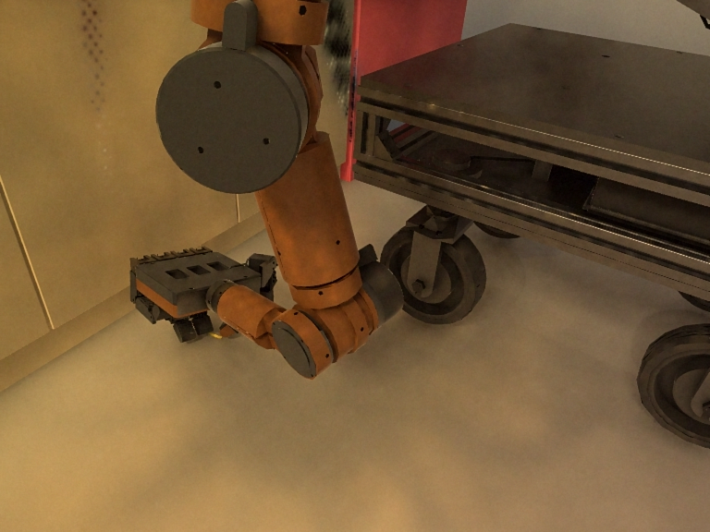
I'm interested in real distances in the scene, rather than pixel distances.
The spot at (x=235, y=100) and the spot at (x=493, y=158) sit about 49.1 centimeters from each other.
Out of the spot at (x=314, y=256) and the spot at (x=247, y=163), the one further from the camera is the spot at (x=314, y=256).
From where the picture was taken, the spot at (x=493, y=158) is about 74.7 centimeters away.
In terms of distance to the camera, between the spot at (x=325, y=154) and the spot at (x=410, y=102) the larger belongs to the spot at (x=410, y=102).
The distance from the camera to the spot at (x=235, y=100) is 34.2 centimeters.
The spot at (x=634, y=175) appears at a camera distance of 51.7 centimeters.
